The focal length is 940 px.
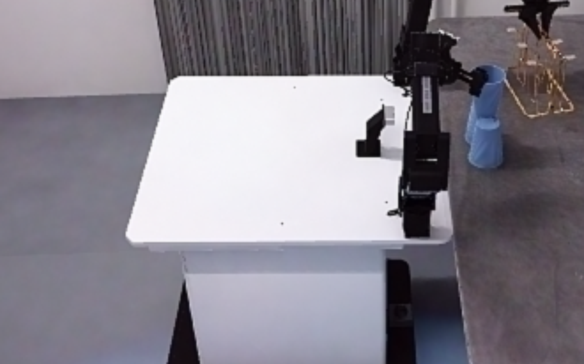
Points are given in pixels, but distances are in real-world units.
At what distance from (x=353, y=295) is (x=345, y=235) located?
32.3 cm

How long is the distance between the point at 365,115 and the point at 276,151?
26.5cm

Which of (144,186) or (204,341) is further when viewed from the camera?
(204,341)

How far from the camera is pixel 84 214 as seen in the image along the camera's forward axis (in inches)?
133.41

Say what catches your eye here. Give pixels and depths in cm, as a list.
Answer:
- blue cup (480, 156): 222.1 cm

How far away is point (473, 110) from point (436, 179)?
59.0cm

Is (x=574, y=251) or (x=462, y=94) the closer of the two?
(x=574, y=251)

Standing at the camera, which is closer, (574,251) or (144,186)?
(574,251)

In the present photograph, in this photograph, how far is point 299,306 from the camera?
7.809 ft

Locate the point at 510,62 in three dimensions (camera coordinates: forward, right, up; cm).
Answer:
(259.6, 61.2, 33.4)

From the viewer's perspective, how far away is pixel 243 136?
237.6 centimetres

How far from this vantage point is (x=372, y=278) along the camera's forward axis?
2.308m

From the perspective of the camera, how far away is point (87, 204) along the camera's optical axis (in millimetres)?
3433

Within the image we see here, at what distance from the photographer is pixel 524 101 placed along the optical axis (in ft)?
8.015

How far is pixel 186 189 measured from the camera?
87.52 inches

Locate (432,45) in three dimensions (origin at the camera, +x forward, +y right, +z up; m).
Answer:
(1.933, 0.292, 0.284)

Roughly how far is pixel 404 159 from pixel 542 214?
528mm

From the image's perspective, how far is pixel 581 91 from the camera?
246.5 centimetres
